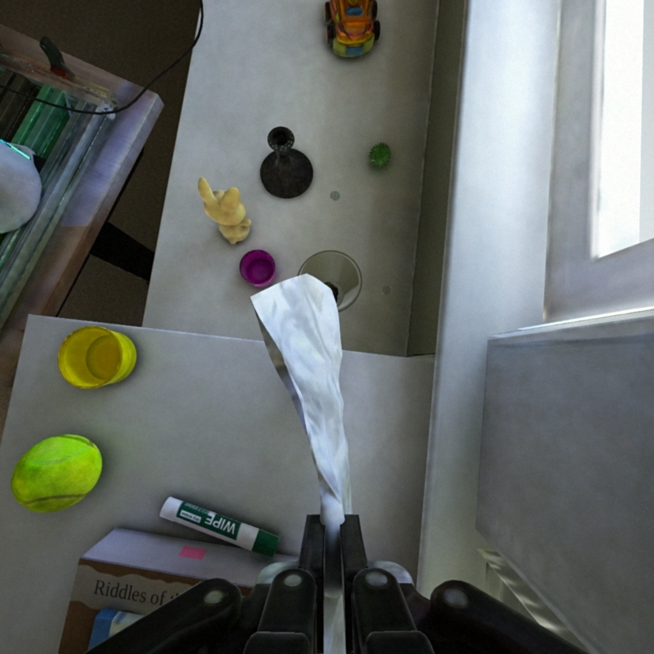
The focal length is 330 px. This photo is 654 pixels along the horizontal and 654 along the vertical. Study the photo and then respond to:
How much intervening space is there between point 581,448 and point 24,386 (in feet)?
1.555

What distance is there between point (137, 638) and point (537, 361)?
23.1 centimetres

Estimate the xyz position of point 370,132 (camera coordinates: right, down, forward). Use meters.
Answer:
(0.080, -0.360, 0.607)

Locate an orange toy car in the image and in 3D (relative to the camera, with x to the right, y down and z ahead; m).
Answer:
(360, 34), at (0.059, -0.520, 0.582)

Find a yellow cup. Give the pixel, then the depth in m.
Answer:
[78,364], 0.325 m

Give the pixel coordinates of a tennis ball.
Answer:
(64, 473)

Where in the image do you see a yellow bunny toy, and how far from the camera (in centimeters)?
[226,205], 46.8 centimeters

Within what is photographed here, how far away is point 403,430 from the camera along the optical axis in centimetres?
34.2

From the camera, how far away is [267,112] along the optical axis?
1.990 feet

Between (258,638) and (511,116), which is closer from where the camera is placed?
(258,638)

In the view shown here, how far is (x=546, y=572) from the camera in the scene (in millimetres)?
183

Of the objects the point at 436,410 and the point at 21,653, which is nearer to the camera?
the point at 436,410

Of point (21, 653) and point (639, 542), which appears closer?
point (639, 542)

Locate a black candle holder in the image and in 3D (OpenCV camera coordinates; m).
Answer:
[288, 164], at (-0.064, -0.275, 0.555)

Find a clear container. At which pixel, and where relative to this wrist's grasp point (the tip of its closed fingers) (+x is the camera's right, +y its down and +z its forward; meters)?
[319, 266], offset (-0.014, -0.177, 0.384)

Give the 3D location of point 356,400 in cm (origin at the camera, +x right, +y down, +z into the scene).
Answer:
(3.1, 7.7, 34.4)

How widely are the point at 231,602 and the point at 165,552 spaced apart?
0.292 meters

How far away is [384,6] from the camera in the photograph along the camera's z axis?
637 mm

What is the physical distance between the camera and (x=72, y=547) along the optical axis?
1.057ft

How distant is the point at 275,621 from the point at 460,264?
277mm

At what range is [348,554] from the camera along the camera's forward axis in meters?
0.099

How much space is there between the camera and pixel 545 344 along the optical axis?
0.207m

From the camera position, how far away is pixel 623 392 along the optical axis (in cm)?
15.0
